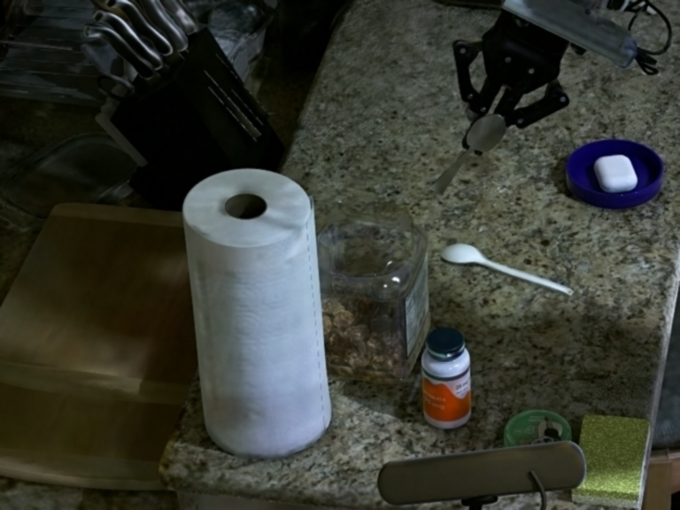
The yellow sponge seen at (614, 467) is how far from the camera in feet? 8.2 ft
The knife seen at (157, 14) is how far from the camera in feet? 9.7 ft
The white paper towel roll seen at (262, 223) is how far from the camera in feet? 7.9 ft
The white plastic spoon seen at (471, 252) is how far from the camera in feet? 9.2 ft
